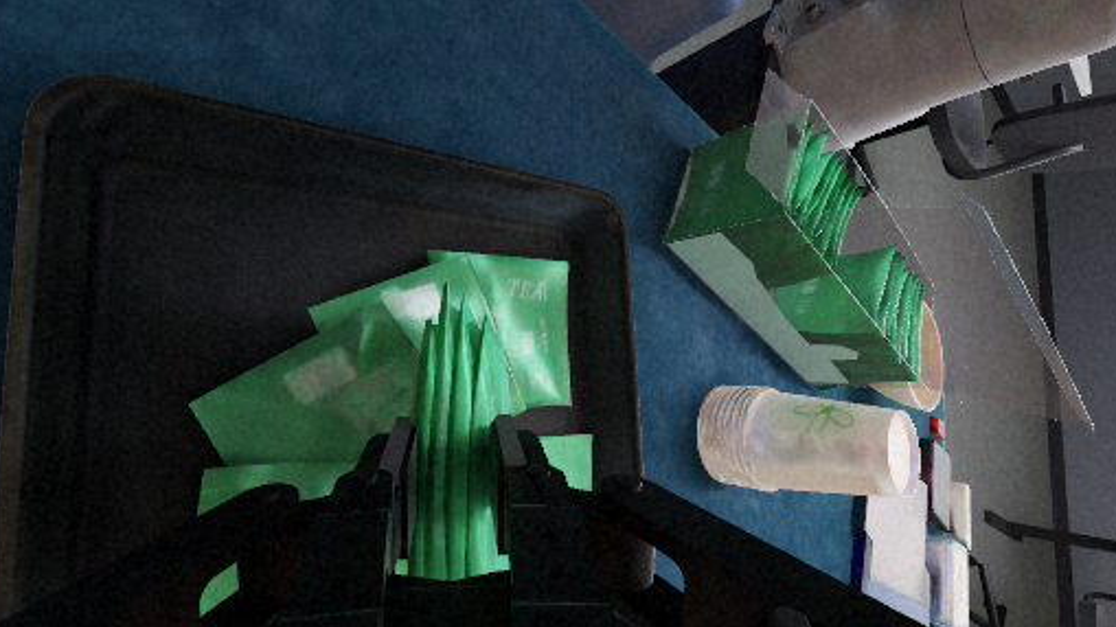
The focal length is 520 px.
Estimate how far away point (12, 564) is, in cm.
14.7
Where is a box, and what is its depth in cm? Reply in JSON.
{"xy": [926, 303], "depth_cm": 32.2}
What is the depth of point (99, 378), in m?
0.189
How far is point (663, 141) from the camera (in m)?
0.406
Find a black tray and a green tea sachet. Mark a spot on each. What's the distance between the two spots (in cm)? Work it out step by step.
Black tray: at (126, 183), depth ≈ 20.0 cm
Green tea sachet: at (305, 393), depth ≈ 22.0 cm
Offset in the image plane ≈ 10.4 cm
Depth offset = 22.0 - 20.0 = 2.0 cm
Distance = sqrt(offset in the image plane^2 + depth offset^2) = sqrt(10.4^2 + 2.0^2) = 10.6 cm
